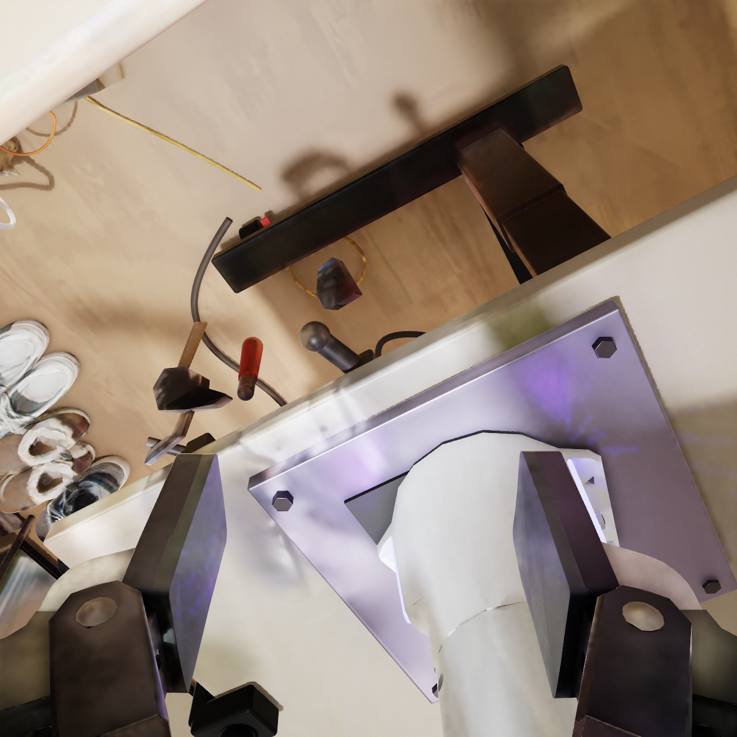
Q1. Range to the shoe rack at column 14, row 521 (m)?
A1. About 1.562 metres.

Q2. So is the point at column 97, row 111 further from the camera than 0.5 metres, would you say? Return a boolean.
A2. True

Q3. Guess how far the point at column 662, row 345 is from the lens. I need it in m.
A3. About 0.495 metres.

